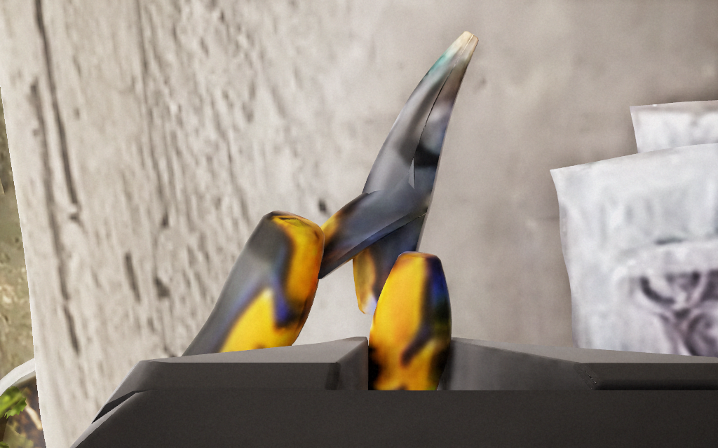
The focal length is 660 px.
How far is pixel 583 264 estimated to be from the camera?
0.364 feet

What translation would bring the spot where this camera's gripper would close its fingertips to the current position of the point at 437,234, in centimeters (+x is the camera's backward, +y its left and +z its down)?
(-1.2, -0.9, -2.7)

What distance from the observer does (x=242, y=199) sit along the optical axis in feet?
0.504

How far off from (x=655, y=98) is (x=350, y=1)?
2.59 inches

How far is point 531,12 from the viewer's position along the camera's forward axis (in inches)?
5.24

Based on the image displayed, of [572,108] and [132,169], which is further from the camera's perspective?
[132,169]

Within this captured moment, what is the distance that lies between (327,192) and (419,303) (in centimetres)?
4.9

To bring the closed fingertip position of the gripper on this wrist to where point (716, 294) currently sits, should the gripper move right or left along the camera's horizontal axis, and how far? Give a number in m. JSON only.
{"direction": "right", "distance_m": 0.050}

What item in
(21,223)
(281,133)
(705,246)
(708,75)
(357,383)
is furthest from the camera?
(21,223)

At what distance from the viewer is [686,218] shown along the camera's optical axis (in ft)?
0.348

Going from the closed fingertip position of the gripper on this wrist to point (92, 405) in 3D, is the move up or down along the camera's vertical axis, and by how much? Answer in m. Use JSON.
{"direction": "down", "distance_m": 0.018}

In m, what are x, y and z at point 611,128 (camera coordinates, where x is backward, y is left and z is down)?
(-0.132, -0.051, -0.019)

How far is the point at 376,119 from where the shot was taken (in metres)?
0.144

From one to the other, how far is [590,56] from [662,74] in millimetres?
14

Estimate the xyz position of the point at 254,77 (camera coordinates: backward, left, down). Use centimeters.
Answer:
(-14.9, 2.4, -3.3)

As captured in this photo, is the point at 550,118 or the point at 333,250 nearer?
the point at 333,250

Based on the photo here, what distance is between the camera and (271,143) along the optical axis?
15.0 centimetres

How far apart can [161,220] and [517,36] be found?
92mm

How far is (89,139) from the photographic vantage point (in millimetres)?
162

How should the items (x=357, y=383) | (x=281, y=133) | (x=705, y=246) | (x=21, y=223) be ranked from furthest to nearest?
(x=21, y=223) → (x=281, y=133) → (x=705, y=246) → (x=357, y=383)

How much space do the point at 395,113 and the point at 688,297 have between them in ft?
0.223

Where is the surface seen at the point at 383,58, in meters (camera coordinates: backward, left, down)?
(-0.141, -0.005, -0.036)

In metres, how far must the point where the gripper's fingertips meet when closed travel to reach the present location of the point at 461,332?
0.020

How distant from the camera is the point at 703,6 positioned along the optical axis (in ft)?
0.411

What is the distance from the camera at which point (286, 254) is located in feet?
0.340

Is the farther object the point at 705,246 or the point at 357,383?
the point at 705,246

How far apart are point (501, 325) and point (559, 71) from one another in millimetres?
55
